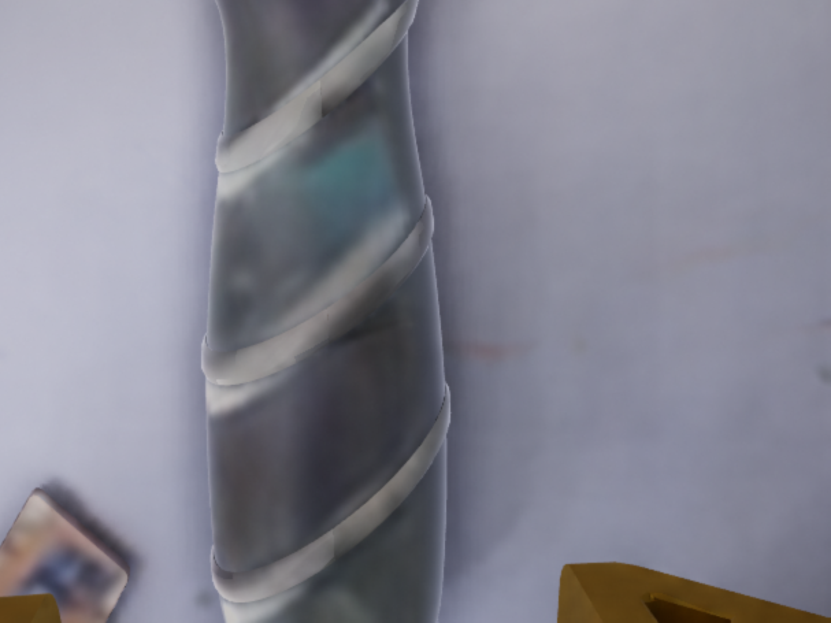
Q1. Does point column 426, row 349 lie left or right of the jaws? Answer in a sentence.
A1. To bring the tool in line with point column 426, row 349, nudge it right.

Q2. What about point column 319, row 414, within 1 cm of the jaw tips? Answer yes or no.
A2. No.

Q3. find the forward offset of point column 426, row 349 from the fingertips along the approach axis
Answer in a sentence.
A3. In the pointing direction, the distance still to close between the jaws and point column 426, row 349 is 1.2 in.

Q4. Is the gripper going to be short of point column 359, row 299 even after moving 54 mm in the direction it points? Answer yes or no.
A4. No.

